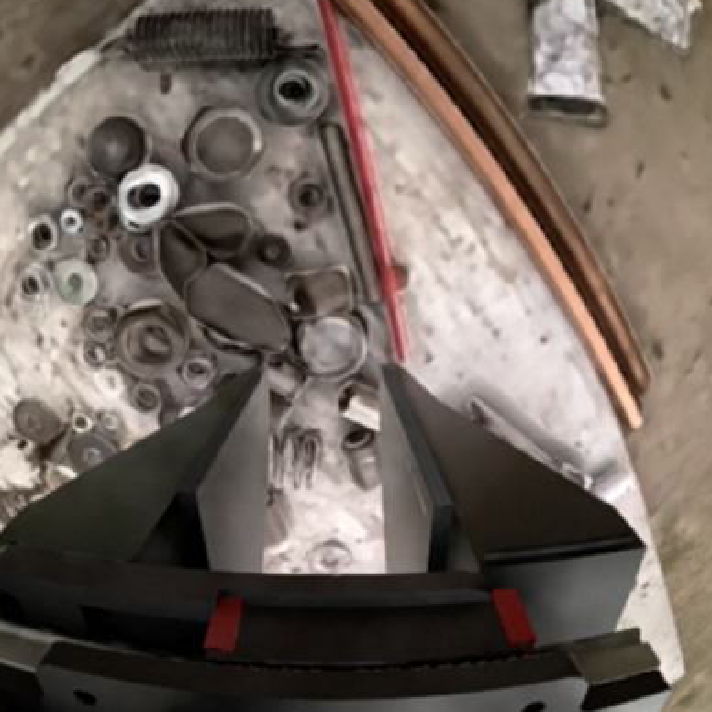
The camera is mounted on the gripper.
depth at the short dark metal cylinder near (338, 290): 6 inches
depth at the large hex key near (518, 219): 6 inches
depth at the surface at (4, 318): 6 inches
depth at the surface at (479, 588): 2 inches
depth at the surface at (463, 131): 6 inches
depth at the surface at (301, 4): 5 inches
